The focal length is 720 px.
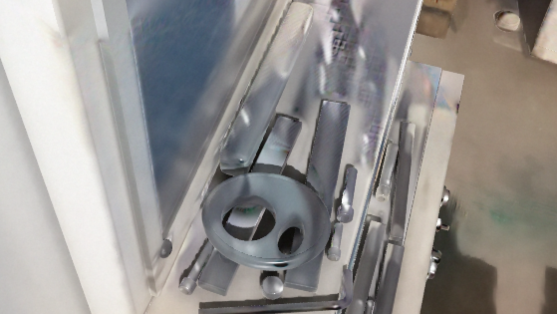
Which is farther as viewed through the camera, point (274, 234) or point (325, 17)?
point (325, 17)

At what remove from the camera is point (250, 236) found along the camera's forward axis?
402mm

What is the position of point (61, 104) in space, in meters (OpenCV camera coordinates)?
(-0.072, -0.018, 0.238)

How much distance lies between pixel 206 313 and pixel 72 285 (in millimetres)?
71

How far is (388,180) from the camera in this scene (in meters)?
0.746

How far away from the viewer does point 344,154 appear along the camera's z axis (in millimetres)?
452

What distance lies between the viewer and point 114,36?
24.0cm

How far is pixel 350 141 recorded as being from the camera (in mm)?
459

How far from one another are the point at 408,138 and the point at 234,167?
1.322 ft

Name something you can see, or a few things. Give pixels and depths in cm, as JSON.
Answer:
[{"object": "flat grey bar", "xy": [327, 175], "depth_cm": 43.2}, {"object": "small cap screw", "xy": [350, 183], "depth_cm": 42.8}, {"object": "metal flange", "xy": [284, 204], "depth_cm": 39.9}, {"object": "short grey bar", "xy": [279, 147], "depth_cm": 44.2}]

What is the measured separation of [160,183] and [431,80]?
57.9cm

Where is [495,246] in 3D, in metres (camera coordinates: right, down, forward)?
(0.555, 0.229, 1.835)

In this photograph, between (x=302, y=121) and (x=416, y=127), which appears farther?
(x=416, y=127)

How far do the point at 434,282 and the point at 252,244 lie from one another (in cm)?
146.0

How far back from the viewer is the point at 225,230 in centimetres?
38.7

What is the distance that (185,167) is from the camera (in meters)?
0.379

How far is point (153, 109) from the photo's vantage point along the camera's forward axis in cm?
30.6
